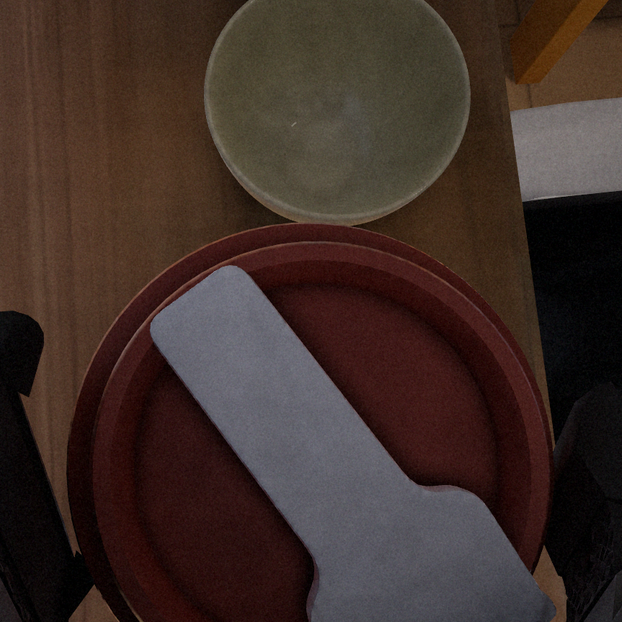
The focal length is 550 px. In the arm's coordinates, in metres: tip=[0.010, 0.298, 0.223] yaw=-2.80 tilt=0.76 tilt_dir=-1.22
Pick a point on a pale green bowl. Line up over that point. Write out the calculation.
Pale green bowl: at (367, 75)
Spot straight below the gripper: (286, 398)
Error right in the picture ~ 0.042 m
Error up in the picture ~ 0.164 m
Picture right, in the arm's axes = (cos(yaw), sin(yaw)) = (cos(-2.80), sin(-2.80)) = (-0.942, -0.335)
Picture up, in the arm's axes = (-sin(yaw), cos(yaw)) = (0.335, -0.942)
Move = error right * picture right + error up * picture up = 0.042 * (-0.942, -0.335) + 0.164 * (0.335, -0.942) = (0.015, -0.169) m
Target = tip + move = (0.010, 0.298) + (0.015, -0.169) = (0.025, 0.129) m
Length of the move = sqrt(0.015**2 + (-0.169)**2) = 0.170 m
Already lined up (within 0.02 m)? 0.170 >= 0.02, so no
